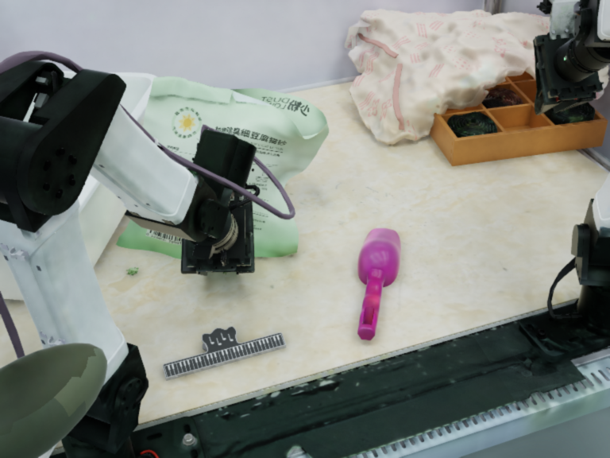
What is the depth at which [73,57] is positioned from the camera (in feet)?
4.390

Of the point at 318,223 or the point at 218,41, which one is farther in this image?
the point at 218,41

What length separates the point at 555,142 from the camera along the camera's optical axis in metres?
1.268

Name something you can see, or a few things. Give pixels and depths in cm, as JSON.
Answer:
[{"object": "purple scoop", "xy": [376, 269], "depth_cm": 100.3}, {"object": "black bag clip", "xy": [215, 348], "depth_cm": 91.4}]

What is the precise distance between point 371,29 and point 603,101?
1.440 ft

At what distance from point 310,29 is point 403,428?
2.926ft

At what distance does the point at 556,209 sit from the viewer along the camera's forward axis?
115.0 centimetres

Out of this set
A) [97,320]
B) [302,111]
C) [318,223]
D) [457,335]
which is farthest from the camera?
[318,223]

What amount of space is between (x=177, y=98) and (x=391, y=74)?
0.437 metres

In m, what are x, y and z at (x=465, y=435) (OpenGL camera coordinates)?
(0.175, -0.224, -0.826)

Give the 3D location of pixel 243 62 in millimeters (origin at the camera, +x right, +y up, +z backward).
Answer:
(-118, 320, -1464)

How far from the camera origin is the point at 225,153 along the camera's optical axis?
832 millimetres

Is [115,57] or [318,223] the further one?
[115,57]

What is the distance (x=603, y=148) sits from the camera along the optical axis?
4.500 ft

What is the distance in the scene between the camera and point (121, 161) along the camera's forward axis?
2.125 feet

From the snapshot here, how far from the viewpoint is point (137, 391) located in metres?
0.728

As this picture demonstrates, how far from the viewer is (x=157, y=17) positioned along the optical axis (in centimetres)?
135.4

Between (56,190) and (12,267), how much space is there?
0.101m
